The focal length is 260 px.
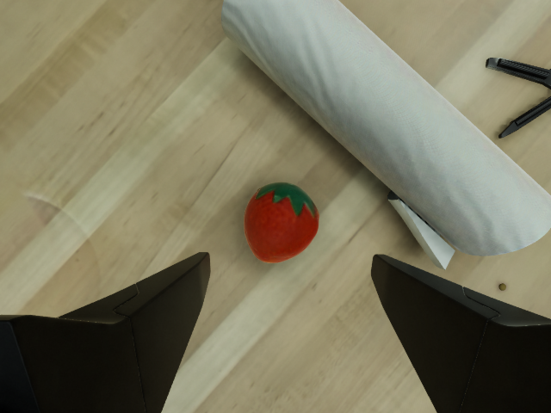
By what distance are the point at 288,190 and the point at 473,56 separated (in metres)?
0.170

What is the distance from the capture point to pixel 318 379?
0.173m

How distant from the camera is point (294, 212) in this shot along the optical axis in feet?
0.448

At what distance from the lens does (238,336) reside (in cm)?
17.2

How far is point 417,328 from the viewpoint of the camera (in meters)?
0.078

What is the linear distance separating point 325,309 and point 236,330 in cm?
6.2

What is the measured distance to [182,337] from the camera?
0.080 metres

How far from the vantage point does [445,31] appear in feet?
0.594

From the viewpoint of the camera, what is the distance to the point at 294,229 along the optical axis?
13.6 centimetres

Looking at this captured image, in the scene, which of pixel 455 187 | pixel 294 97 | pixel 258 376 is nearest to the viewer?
pixel 455 187

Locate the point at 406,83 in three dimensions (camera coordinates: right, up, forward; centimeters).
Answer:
(6.4, 6.0, 12.4)

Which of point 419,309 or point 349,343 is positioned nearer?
point 419,309

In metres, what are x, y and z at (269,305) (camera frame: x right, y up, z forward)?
(-0.004, -0.067, 0.173)

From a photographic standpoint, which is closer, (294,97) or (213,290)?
(294,97)

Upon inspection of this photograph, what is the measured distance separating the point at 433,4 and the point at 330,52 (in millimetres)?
123

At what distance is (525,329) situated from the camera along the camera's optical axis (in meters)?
0.049

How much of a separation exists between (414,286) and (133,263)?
0.167 m
